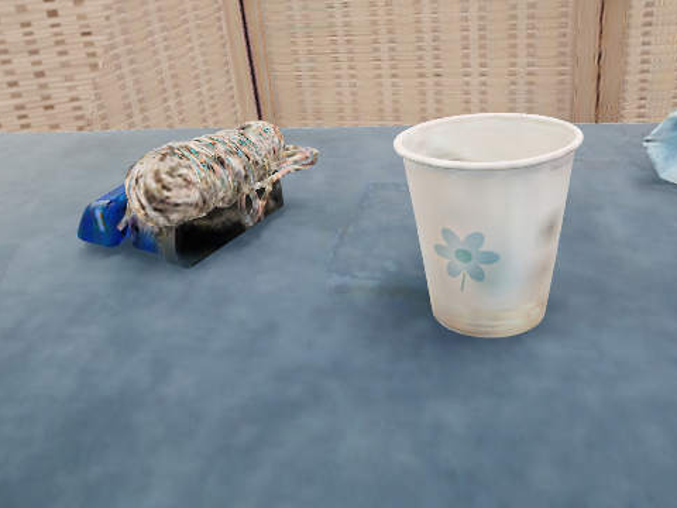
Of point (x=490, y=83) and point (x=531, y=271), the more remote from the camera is point (x=490, y=83).
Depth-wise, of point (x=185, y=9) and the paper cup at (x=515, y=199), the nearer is the paper cup at (x=515, y=199).
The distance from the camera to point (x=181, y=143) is 14.3in.
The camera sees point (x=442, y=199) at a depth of 10.2in.
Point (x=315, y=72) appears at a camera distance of 39.2in.
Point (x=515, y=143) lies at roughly 11.9in from the camera.
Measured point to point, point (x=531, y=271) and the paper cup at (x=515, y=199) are 1.5in apart.
